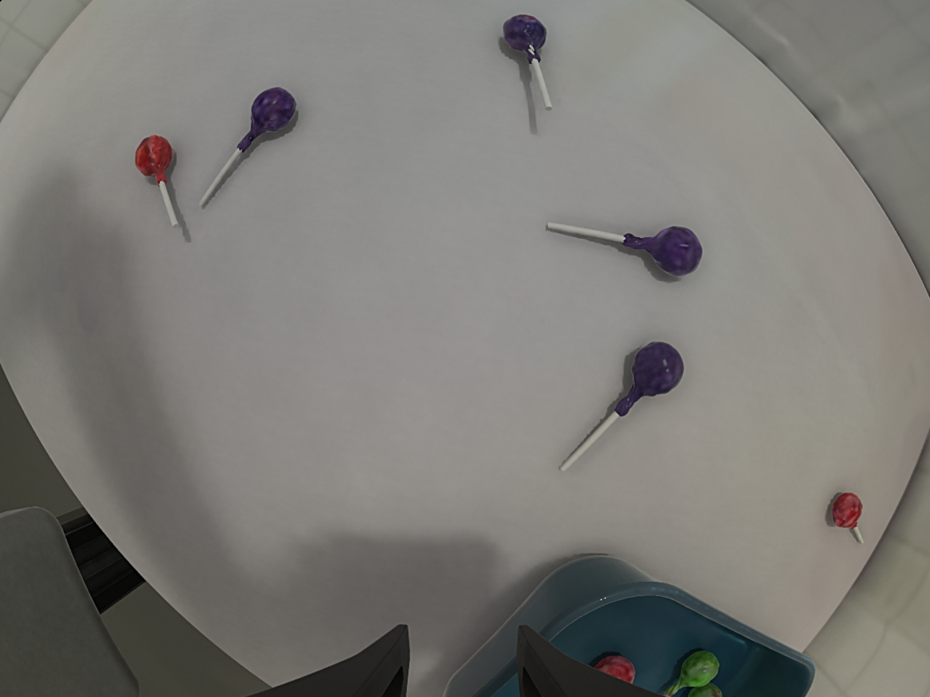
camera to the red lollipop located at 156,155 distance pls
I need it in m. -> 0.173
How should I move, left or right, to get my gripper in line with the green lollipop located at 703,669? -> right
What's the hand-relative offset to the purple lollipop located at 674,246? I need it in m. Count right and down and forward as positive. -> [0.103, -0.145, 0.070]
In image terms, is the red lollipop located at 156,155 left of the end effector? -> Yes.
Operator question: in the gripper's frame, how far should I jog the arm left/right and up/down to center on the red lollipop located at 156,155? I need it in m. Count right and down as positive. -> [-0.186, -0.214]
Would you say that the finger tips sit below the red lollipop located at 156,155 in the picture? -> Yes.
